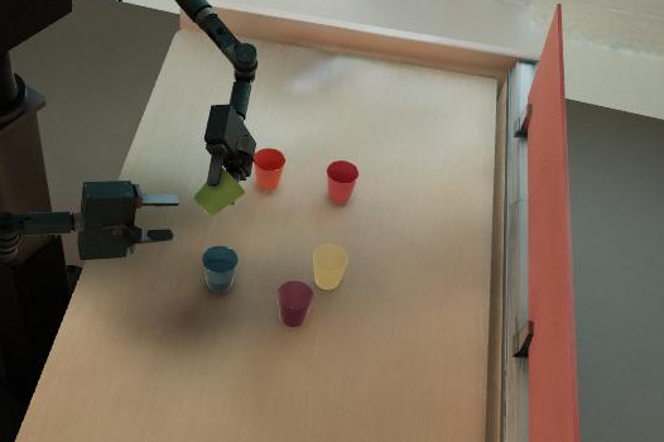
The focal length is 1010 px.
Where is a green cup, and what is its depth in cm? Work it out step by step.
Pixel: (216, 197)
Edges: (201, 208), (235, 179)
Apparent size = sqrt((235 - 201)**2 + (208 - 179)**2) = 45 px
Real size ~ 8.8 cm
Distance = focal length * real size / apparent size = 1010 * 8.8 / 45 = 197.5 cm
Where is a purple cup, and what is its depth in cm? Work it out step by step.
Pixel: (294, 313)
Edges: (295, 280), (295, 327)
Apparent size = 327 - 280 = 47 px
Real size ~ 9.9 cm
Distance = focal length * real size / apparent size = 1010 * 9.9 / 47 = 212.7 cm
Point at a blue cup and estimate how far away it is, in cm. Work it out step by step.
Pixel: (221, 269)
Edges: (220, 246), (220, 291)
Apparent size = 291 - 246 = 45 px
Real size ~ 9.8 cm
Distance = focal length * real size / apparent size = 1010 * 9.8 / 45 = 220.0 cm
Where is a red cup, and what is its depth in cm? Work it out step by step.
Pixel: (268, 166)
Edges: (269, 148), (269, 190)
Apparent size = 190 - 148 = 42 px
Real size ~ 10.2 cm
Distance = focal length * real size / apparent size = 1010 * 10.2 / 42 = 245.3 cm
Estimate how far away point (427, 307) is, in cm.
223.7
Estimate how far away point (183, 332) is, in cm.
212.9
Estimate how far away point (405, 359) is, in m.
2.14
